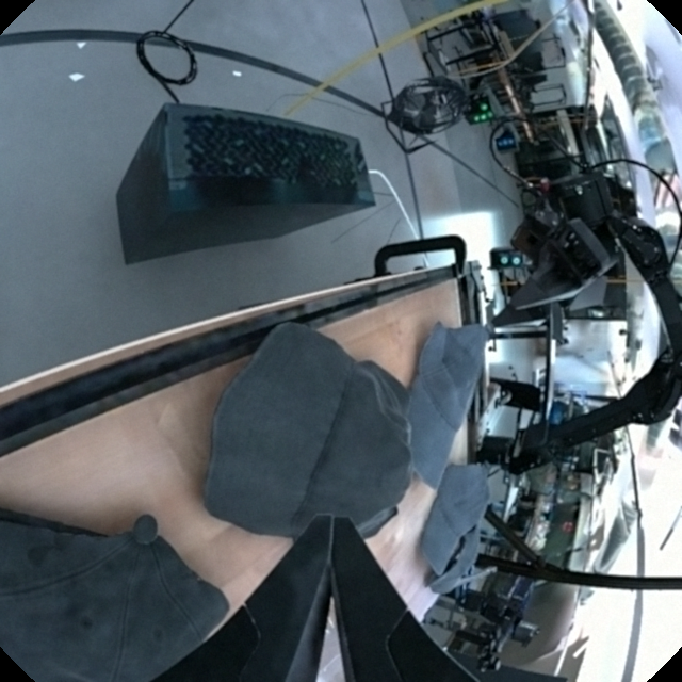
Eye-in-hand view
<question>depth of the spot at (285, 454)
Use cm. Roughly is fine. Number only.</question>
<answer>17</answer>
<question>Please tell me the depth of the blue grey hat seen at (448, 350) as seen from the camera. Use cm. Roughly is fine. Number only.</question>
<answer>38</answer>
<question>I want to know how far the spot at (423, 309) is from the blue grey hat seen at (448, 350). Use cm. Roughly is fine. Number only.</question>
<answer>6</answer>
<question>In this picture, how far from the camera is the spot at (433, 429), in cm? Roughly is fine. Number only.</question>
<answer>35</answer>
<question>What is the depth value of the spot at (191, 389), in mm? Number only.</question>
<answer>171</answer>
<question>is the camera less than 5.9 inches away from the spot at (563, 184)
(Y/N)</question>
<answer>N.</answer>
